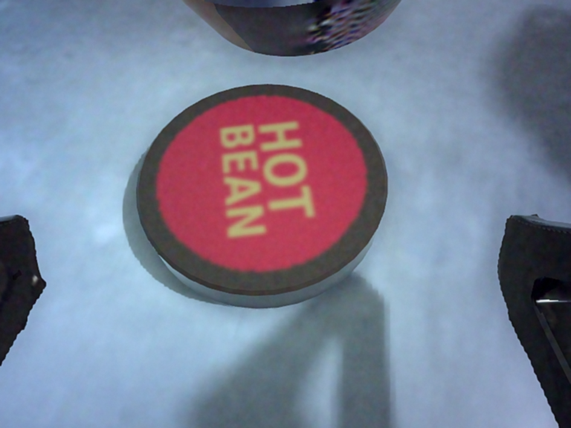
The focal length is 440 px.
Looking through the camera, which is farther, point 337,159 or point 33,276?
point 337,159

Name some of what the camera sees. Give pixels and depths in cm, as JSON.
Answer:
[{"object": "red round lid", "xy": [259, 169], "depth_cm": 12.4}]

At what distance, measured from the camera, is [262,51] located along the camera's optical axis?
16.1 cm

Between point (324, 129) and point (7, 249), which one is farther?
point (324, 129)

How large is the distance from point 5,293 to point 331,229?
7.3 centimetres

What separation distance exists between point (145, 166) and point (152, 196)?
0.011 metres

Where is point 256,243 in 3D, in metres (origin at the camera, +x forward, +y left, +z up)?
(0.113, 0.008, -0.008)

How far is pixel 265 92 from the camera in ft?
0.455

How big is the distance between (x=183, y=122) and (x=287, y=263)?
0.057 m

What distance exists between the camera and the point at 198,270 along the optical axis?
0.110 m

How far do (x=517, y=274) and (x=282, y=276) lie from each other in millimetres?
52

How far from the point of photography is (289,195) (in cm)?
12.0

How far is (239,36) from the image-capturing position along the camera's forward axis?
15.0 centimetres

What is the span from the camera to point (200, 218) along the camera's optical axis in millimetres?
117

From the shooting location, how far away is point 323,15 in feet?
0.431

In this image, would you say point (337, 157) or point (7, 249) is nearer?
point (7, 249)

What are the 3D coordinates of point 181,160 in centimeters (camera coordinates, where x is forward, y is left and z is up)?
(12.7, 3.0, 1.5)

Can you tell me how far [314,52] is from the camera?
0.161 meters
